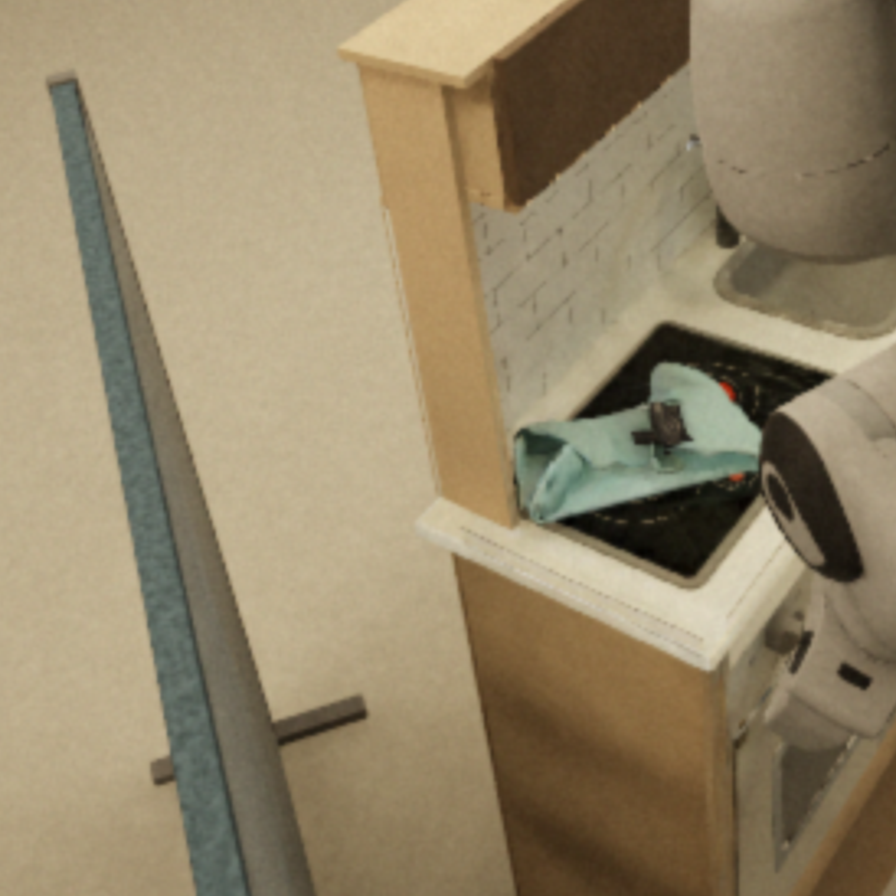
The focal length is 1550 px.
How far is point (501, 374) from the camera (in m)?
1.327
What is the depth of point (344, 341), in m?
2.640
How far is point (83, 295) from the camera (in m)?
2.886
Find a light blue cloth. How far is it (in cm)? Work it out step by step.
Location: (593, 462)
Endpoints: (516, 464), (741, 410)
Span in pixels = sqrt((741 - 516)^2 + (464 - 410)^2) = 231 px
Physical span: about 19.3 cm
Depth = focal length * physical span / span in pixels = 1550 * 19.3 / 231 = 129.5 cm
